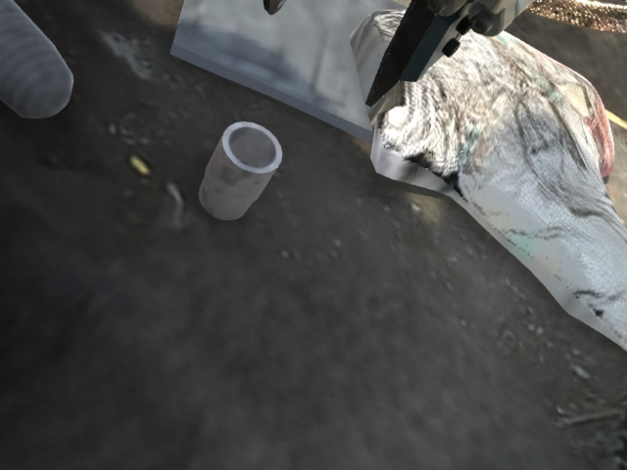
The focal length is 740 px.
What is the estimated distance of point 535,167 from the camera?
402mm

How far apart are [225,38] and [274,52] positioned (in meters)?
0.027

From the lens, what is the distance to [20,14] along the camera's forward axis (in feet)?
1.005

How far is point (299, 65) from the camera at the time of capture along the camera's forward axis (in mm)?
401

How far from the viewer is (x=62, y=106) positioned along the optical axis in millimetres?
313

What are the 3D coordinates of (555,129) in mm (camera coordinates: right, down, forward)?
(136, -59, 415)

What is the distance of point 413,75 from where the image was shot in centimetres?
21.3

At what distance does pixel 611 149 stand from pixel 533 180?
3.79 inches

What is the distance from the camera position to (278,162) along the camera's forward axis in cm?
31.4

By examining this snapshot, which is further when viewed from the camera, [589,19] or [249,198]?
[589,19]

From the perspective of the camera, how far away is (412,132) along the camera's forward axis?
37.1 centimetres

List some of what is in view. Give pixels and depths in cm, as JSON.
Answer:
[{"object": "short grey hollow cylinder", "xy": [234, 175], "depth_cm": 30.8}]

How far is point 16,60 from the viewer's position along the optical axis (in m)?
0.295

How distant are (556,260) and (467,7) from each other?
0.228 m

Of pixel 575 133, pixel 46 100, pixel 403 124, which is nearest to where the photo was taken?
pixel 46 100

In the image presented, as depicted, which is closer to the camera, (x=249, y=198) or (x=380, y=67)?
(x=380, y=67)

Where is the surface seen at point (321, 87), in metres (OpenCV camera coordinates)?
(0.004, -0.079, 0.398)
